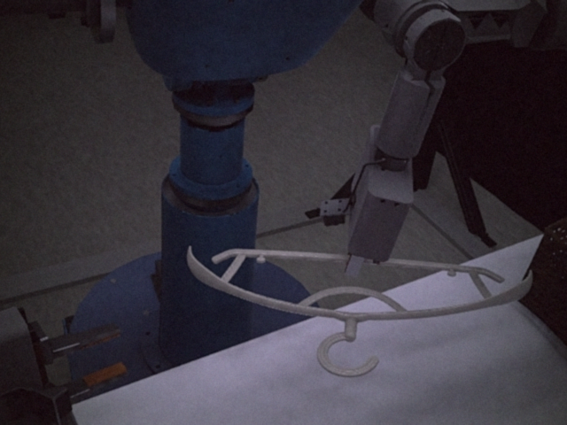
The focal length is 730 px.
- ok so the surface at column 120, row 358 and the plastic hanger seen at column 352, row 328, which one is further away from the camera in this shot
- The surface at column 120, row 358.
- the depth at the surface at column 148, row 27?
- 2.7 feet.
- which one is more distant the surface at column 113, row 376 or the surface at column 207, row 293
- The surface at column 207, row 293.
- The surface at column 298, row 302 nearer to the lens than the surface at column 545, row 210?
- Yes.
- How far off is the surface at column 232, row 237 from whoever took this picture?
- 3.9 feet.
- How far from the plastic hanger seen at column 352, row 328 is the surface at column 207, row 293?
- 1.7 feet.
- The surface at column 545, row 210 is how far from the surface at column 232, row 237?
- 4.5 feet.
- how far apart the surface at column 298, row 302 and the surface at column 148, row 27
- 2.7 feet.
